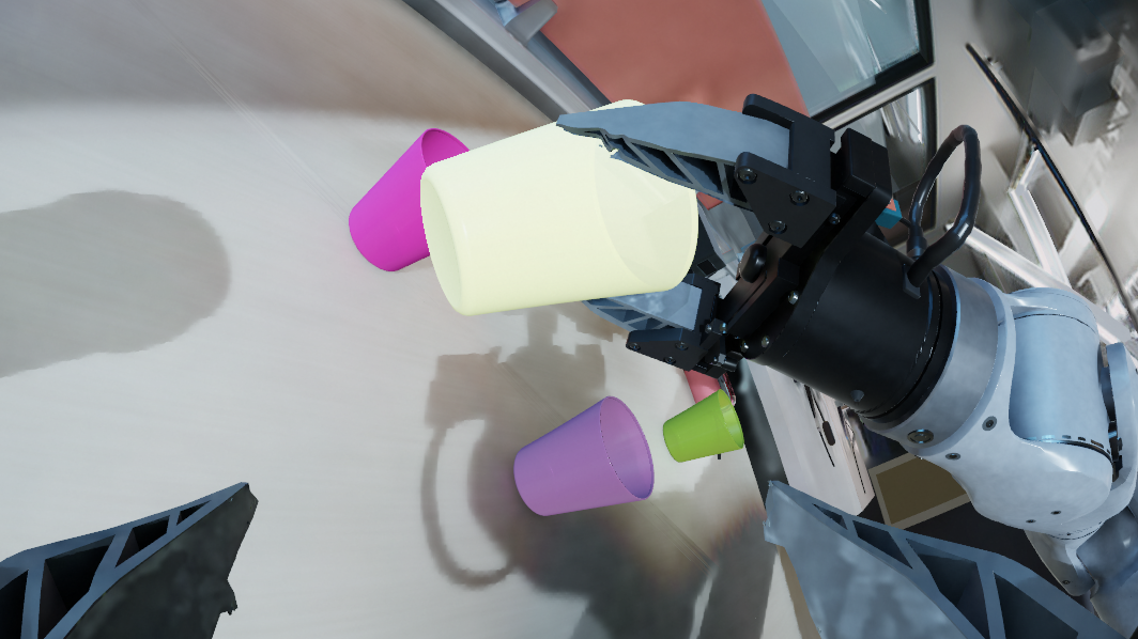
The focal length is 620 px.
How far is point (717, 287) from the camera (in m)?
0.27
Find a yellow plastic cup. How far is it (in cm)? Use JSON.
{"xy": [563, 189], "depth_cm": 19.1}
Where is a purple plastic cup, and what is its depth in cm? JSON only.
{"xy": [554, 464], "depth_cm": 40.9}
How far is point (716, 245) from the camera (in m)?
1.04
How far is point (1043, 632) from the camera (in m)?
0.04
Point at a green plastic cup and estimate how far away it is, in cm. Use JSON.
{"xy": [711, 421], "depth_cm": 67.0}
